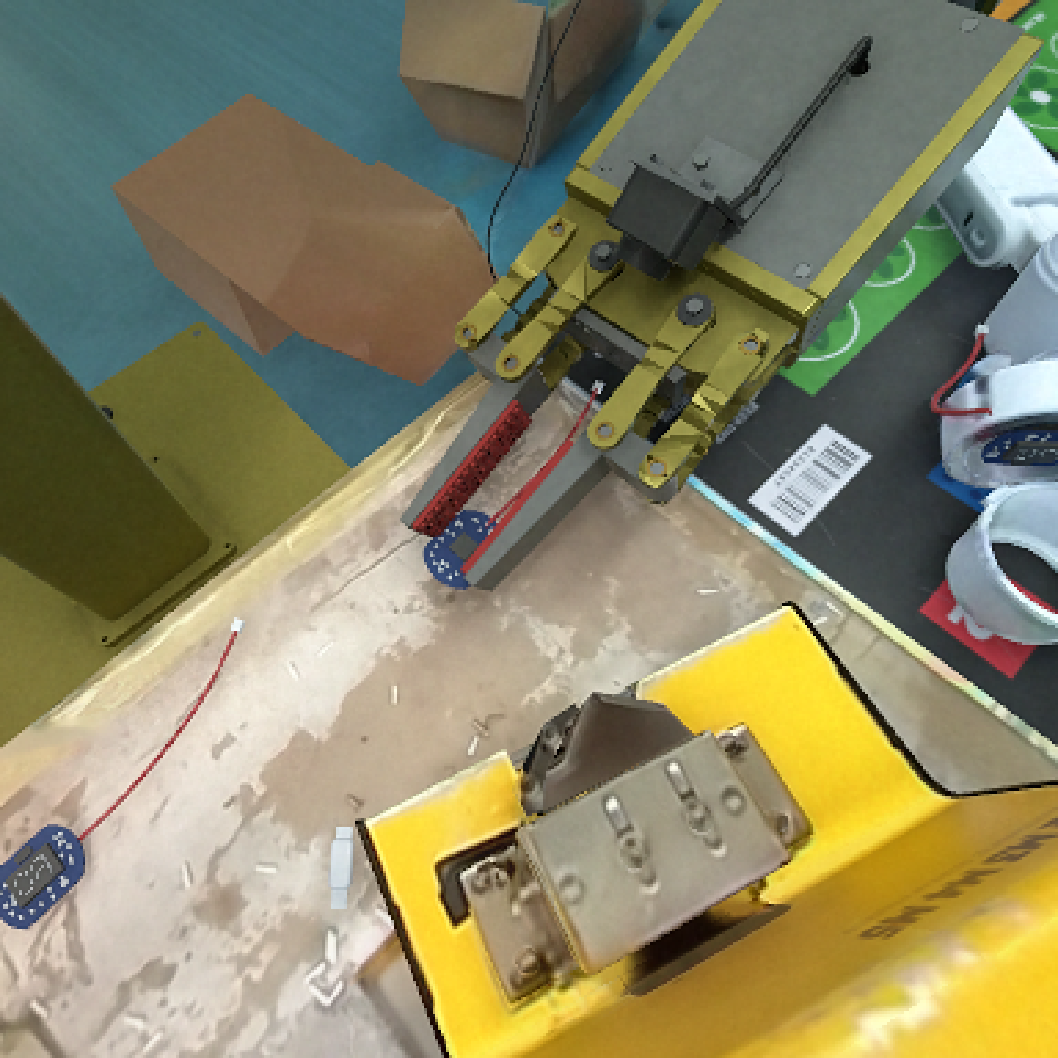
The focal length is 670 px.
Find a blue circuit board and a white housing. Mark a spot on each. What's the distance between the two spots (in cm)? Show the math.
Blue circuit board: pixel (64, 863), depth ≈ 22.3 cm
White housing: pixel (1056, 403), depth ≈ 22.0 cm
Offset across the image ≈ 36.2 cm
Depth offset = 22.3 − 22.0 = 0.3 cm
Straight-line distance = √(offset across the image² + depth offset²) = √(36.2² + 0.3²) = 36.2 cm
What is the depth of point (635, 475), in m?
0.207
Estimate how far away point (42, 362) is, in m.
0.478
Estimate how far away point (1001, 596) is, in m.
0.221
